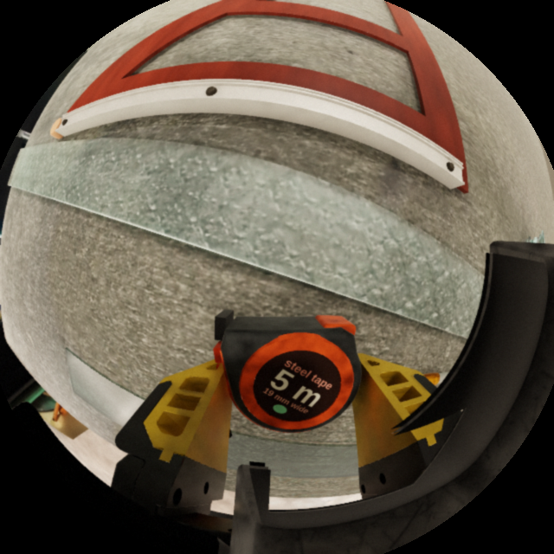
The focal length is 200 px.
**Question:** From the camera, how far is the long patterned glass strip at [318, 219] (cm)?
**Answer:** Around 12.3 centimeters.

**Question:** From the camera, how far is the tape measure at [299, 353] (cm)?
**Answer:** Around 7.9 centimeters.

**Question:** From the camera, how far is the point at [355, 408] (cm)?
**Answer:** Around 8.6 centimeters.

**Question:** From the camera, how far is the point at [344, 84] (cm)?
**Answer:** Around 10.8 centimeters.

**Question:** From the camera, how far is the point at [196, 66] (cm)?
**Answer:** Around 10.0 centimeters.

